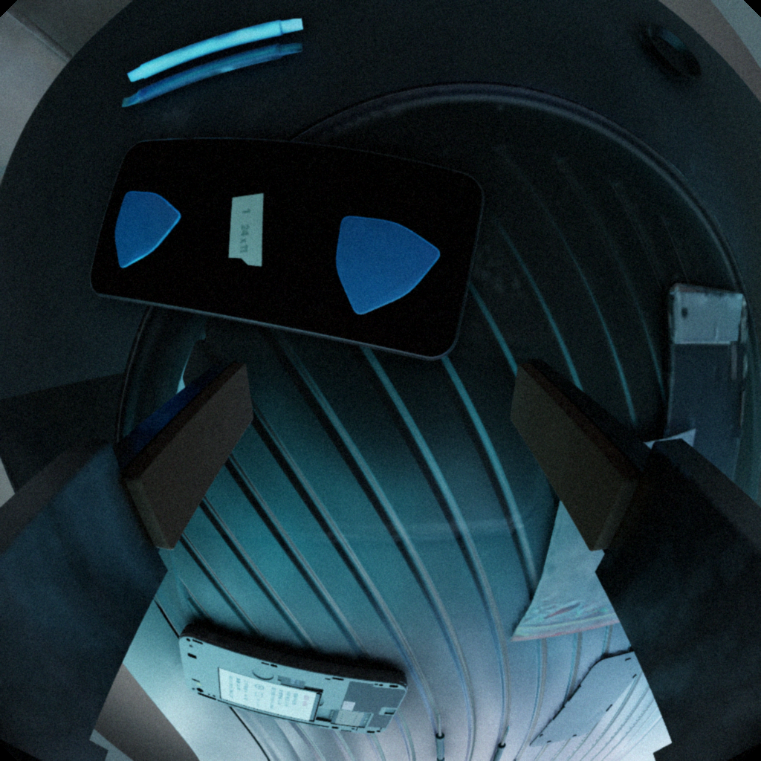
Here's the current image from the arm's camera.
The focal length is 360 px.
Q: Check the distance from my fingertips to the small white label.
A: 7.1 centimetres
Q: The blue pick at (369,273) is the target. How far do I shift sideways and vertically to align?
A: 0.4 centimetres left and 2.5 centimetres up
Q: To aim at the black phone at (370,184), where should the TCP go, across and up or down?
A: 0.4 centimetres left and 5.3 centimetres up
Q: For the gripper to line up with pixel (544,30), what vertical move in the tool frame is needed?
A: 15.1 centimetres up
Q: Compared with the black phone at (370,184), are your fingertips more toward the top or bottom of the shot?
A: bottom
